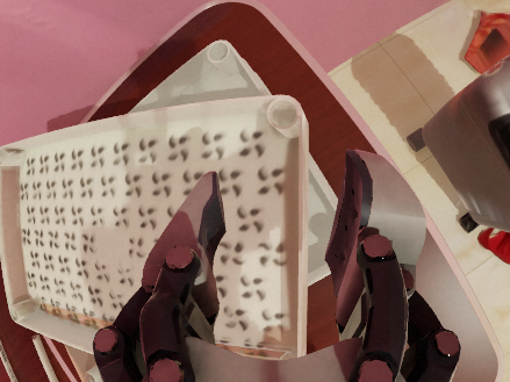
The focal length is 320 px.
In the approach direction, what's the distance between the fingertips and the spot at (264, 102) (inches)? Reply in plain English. I'd say 2.5 inches.
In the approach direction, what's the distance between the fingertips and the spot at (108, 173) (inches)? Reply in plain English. I'd say 2.9 inches.
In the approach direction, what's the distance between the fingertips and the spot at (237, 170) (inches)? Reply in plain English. I'd say 2.2 inches.
